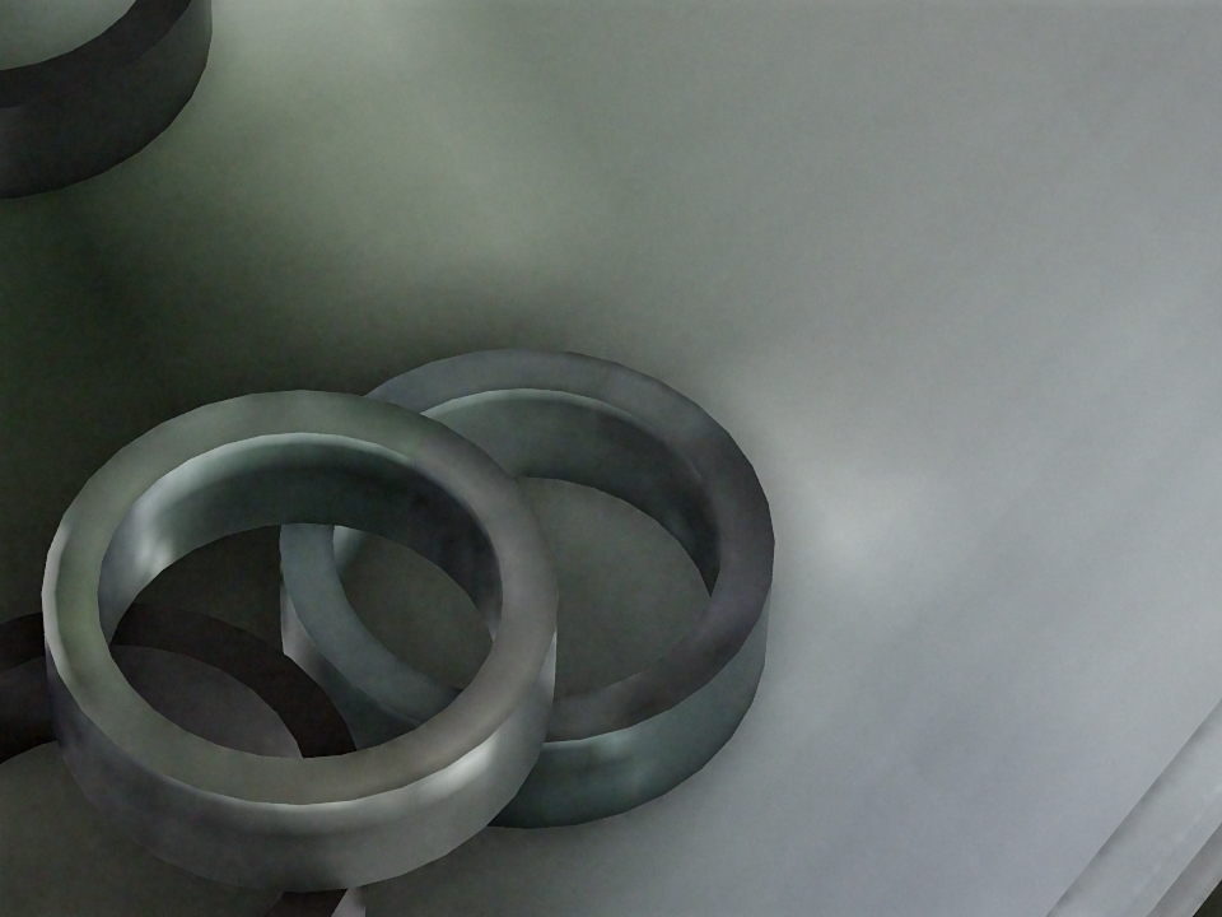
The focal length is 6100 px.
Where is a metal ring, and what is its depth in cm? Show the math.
Location: (135, 525)
Endpoints: (46, 659), (557, 623)
Apparent size = √((557 − 46)² + (659 − 623)²) = 512 px
Physical size ≈ 5.2 cm
Distance = focal length × physical size / apparent size = 6100 × 5.2 / 512 = 62.0 cm
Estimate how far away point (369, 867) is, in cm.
61.9
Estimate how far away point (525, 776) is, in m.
0.629
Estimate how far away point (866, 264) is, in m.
0.695
